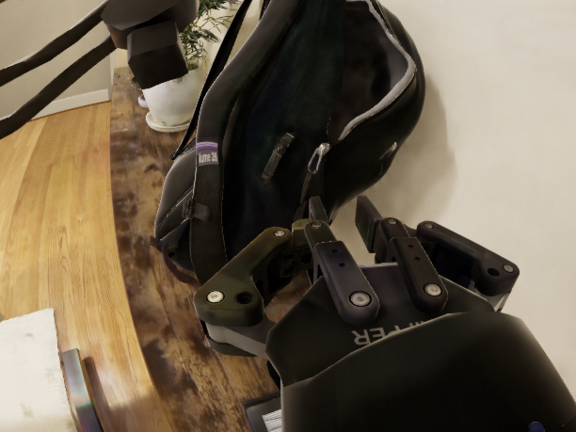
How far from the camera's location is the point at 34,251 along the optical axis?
1031 millimetres

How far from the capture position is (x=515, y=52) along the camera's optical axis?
0.559 feet

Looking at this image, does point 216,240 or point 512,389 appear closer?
point 512,389

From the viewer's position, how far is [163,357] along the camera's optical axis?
28.8 centimetres

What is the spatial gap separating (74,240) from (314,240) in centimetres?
158.1

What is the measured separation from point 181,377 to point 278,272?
259mm

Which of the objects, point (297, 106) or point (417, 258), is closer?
point (417, 258)

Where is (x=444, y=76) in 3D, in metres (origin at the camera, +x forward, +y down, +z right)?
(0.252, -0.162, 0.183)

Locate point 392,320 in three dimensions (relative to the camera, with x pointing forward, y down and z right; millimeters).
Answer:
(76, 32, 32)

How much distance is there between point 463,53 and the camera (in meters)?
0.221

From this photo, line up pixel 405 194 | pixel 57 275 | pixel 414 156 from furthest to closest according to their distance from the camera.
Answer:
pixel 57 275 > pixel 405 194 > pixel 414 156

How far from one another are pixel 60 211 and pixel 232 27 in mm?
1650

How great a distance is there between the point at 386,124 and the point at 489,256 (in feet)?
0.537

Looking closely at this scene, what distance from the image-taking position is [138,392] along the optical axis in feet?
2.558

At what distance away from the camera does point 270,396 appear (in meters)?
0.279

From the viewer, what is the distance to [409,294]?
84 millimetres

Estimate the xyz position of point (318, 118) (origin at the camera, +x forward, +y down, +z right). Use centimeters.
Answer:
(23.6, -8.9, 2.8)

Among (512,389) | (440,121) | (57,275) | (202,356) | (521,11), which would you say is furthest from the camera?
(57,275)

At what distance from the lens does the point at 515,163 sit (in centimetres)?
21.1

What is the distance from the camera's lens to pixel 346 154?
9.76 inches

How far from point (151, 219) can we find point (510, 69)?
55.6 cm

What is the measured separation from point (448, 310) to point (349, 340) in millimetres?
36

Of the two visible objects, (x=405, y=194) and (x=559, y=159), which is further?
(x=405, y=194)
